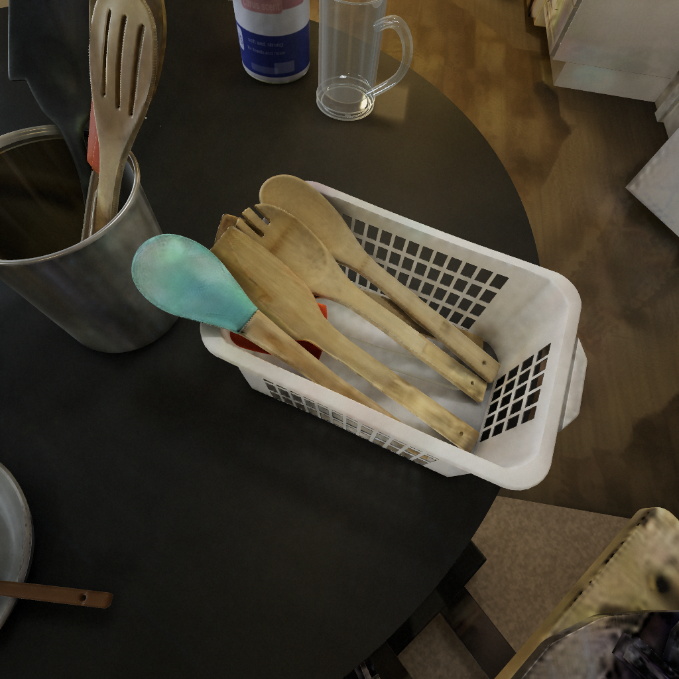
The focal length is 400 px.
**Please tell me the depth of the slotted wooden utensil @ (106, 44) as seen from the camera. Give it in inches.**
~11.0 inches

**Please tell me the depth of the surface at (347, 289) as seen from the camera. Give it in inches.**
~14.2 inches

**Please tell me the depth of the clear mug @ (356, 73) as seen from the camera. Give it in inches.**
~21.5 inches

